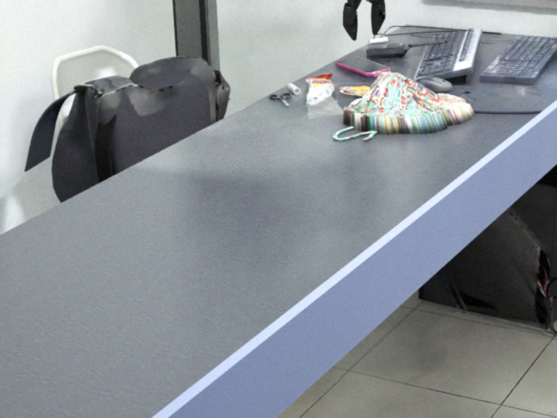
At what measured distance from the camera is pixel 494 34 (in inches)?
156.76

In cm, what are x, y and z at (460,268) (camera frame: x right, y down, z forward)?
(54.3, 17.9, 402.1)

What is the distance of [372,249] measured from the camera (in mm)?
2179

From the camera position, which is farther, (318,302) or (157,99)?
(157,99)

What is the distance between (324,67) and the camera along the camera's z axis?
3688mm

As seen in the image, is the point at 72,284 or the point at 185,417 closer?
the point at 185,417

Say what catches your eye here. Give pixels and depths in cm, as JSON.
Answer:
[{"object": "phone", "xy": [362, 64], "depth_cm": 364.8}, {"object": "multicoloured printed fabric", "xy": [397, 110], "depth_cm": 311.6}, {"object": "black keyboard", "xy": [522, 59], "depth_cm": 359.1}]

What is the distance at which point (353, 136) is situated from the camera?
3.07 metres

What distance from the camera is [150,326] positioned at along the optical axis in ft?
7.13

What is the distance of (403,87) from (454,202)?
0.75m

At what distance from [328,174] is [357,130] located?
31.3 centimetres

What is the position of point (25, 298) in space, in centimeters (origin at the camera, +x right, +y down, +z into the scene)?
(-43.2, 15.3, 229.3)

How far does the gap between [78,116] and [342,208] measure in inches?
42.20

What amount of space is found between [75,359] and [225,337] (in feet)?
0.78

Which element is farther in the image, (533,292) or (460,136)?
(533,292)

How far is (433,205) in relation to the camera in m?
2.36

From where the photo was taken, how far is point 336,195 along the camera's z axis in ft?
8.93

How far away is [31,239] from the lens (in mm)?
2548
